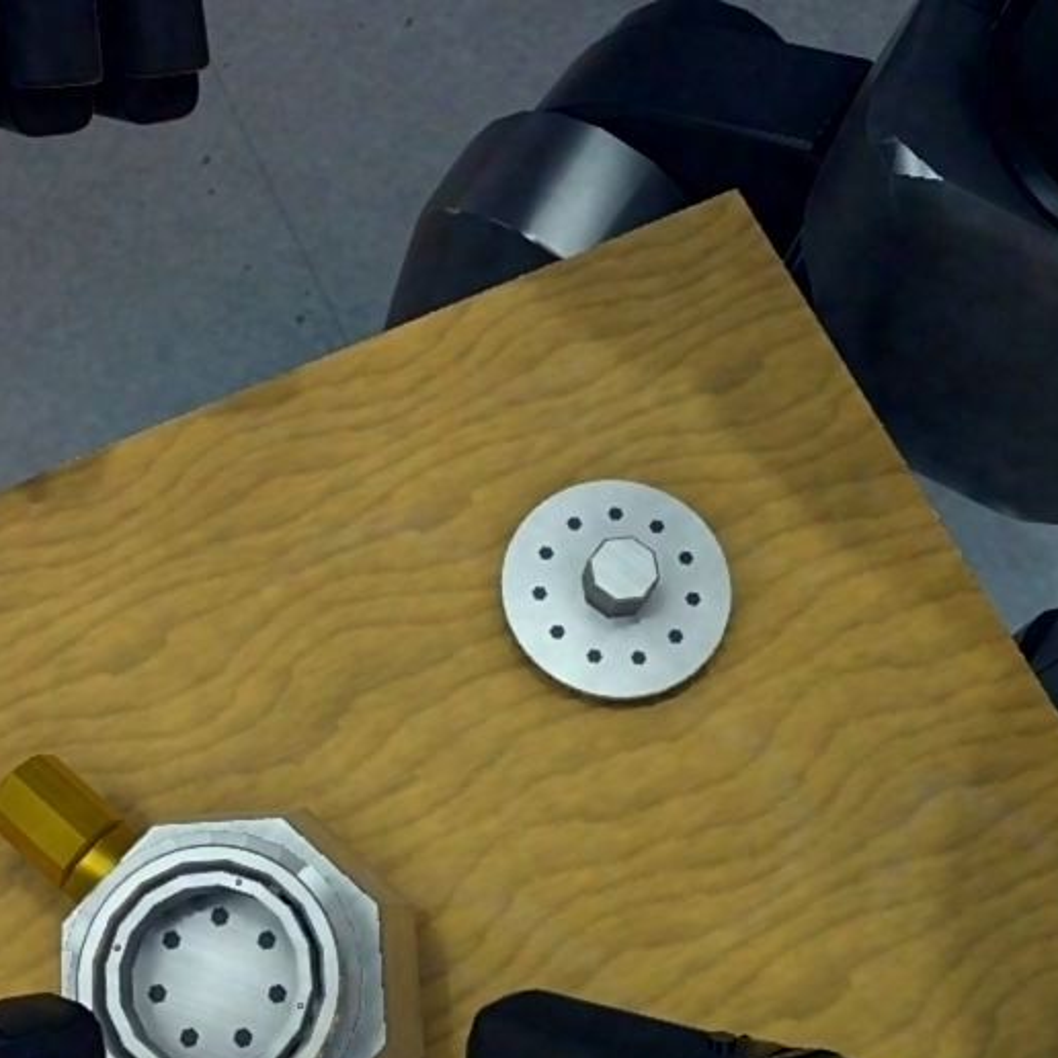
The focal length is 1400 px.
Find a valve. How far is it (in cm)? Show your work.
Location: (44, 812)
Endpoints: (18, 851), (83, 781)
Apparent size = sqrt((83 - 18)**2 + (851 - 781)**2) = 96 px
True size ~ 1.5 cm
Distance = focal length * true size / apparent size = 1400 * 1.5 / 96 = 21.9 cm
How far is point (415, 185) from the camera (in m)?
1.20
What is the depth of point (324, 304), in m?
1.16
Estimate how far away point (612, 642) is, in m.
0.25
